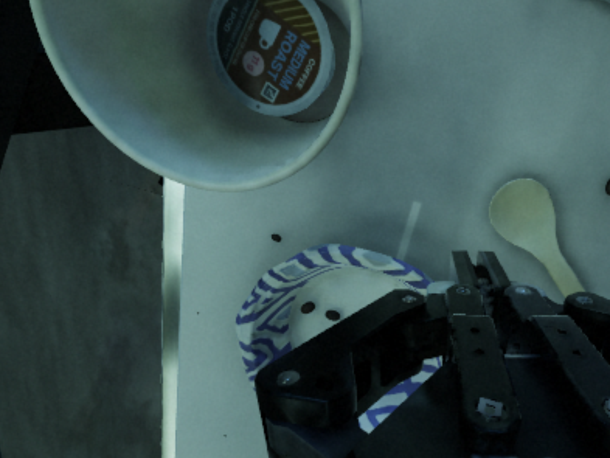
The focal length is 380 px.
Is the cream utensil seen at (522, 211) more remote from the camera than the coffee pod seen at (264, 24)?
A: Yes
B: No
A
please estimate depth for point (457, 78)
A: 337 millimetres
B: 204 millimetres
B
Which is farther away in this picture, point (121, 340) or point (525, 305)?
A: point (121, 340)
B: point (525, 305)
A
